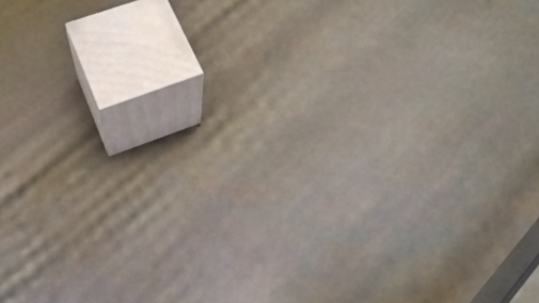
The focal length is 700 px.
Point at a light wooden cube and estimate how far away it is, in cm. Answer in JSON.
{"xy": [149, 52], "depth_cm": 19.0}
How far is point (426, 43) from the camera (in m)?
0.230
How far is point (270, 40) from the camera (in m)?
0.229
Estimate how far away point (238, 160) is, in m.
0.207
